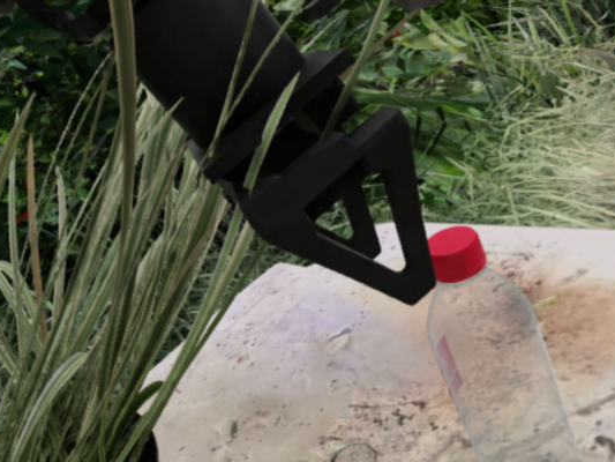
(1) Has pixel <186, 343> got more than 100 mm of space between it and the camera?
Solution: yes
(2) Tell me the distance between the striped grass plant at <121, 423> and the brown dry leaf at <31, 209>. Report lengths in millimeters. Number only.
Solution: 175
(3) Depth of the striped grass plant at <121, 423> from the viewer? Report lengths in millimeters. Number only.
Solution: 365
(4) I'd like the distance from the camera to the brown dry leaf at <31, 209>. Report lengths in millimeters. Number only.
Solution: 459
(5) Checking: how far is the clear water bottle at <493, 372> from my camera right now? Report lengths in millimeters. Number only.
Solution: 377
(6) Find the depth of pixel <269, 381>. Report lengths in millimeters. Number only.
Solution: 678
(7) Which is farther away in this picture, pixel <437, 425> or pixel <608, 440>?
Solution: pixel <437, 425>
